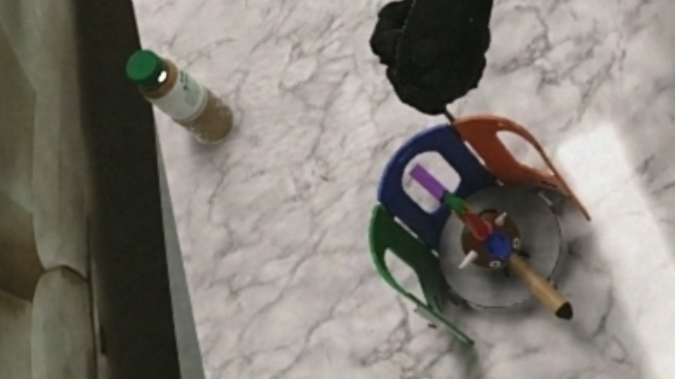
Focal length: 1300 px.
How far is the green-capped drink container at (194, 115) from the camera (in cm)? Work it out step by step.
Real size ~ 5.2 cm
Edges: (165, 113), (194, 77)
Size in pixels = sqrt((194 - 165)**2 + (113 - 77)**2) = 46 px
Distance from the camera = focal length * real size / size in pixels = 1300 * 5.2 / 46 = 147.0 cm
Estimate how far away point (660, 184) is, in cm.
131.6
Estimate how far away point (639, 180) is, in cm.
132.6
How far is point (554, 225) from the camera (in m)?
1.312
